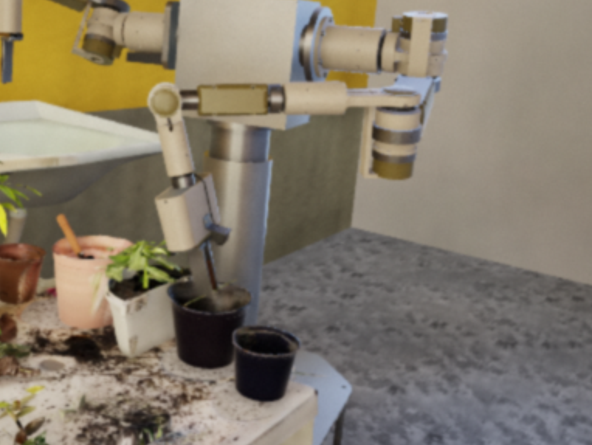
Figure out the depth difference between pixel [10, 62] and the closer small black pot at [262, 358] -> 0.22 m
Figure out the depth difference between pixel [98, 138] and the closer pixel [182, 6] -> 0.52 m
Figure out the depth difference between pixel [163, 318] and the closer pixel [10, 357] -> 0.17 m
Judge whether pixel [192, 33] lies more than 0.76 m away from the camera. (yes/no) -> Yes
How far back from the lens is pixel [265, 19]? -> 1.48 m
